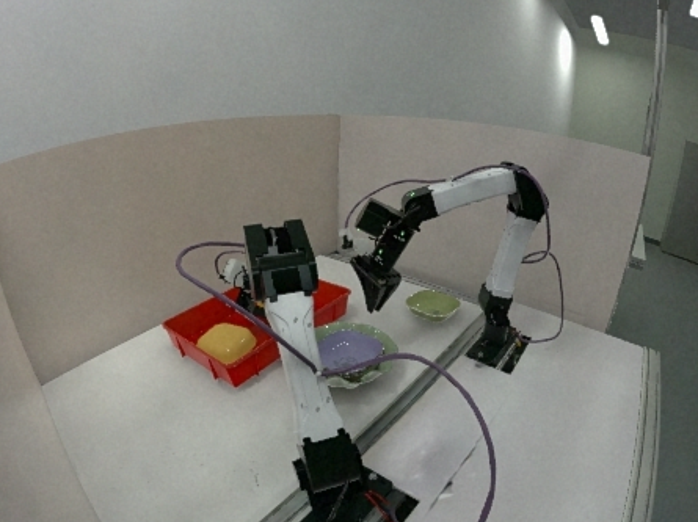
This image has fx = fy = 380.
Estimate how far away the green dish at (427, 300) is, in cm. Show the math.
Physical size ≈ 14.8 cm
Edge pixels: (407, 297), (454, 313)
Apparent size = √((454 − 407)² + (313 − 297)²) = 50 px
Distance = focal length × physical size ÷ apparent size = 380 × 14.8 ÷ 50 = 112.5 cm
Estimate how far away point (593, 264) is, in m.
0.994
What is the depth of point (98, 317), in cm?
77.2
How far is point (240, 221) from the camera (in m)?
1.092
